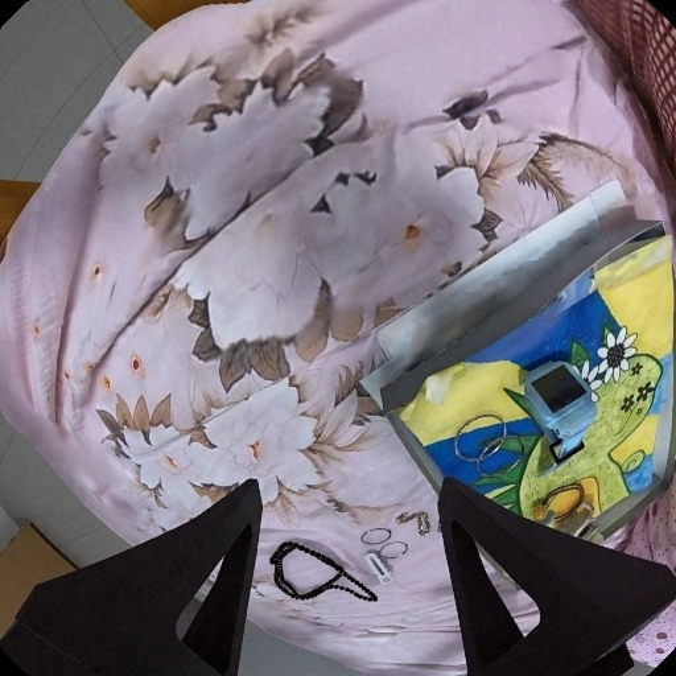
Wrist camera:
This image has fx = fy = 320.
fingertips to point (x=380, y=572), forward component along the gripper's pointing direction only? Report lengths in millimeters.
126mm
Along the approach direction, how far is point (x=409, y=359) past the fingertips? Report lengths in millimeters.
128mm
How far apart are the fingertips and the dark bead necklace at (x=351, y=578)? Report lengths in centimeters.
27.3cm
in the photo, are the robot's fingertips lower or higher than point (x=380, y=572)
higher
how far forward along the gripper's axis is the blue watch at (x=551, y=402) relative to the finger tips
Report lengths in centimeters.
8.0cm
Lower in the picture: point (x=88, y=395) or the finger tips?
the finger tips
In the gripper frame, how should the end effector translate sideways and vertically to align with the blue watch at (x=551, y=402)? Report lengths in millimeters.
right by 139mm, then down by 15mm
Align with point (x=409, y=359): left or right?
right
